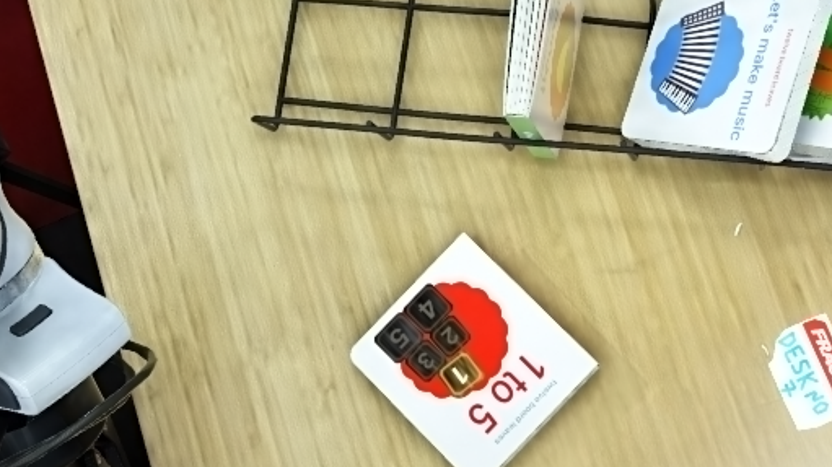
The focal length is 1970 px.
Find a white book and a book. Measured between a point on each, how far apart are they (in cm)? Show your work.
White book: at (746, 54), depth ≈ 99.4 cm
Book: at (482, 368), depth ≈ 102.5 cm
Offset across the image ≈ 20.9 cm
Depth offset = 102.5 - 99.4 = 3.1 cm
Distance = √(offset across the image² + depth offset²) = √(20.9² + 3.1²) = 21.1 cm
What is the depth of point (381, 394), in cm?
104.6
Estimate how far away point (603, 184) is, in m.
1.05
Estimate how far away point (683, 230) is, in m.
1.03
